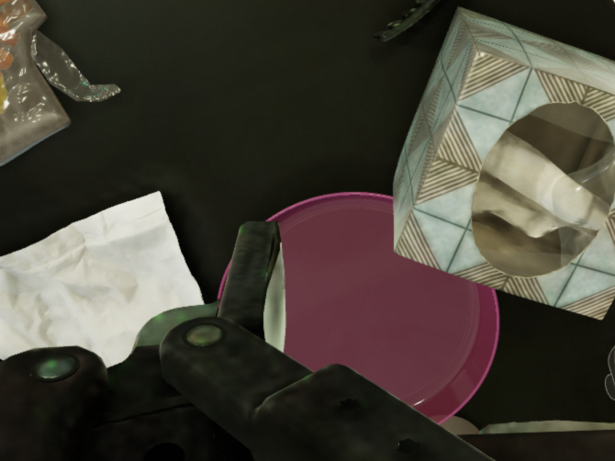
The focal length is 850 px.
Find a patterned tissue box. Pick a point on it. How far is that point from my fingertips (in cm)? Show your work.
Where the fingertips would meet: at (494, 230), depth ≈ 17.3 cm
Patterned tissue box: at (508, 84), depth ≈ 39.6 cm
Forward = object depth − fingertip depth = 39.6 − 17.3 = 22.3 cm
Right of the fingertips ≈ 4.4 cm
Down from the fingertips ≈ -4.3 cm
Distance = √(forward² + right² + down²) = √(22.3² + 4.4² + (-4.3)²) = 23.1 cm
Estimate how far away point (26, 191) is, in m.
0.56
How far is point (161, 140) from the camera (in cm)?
55.1
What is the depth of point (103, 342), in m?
0.58
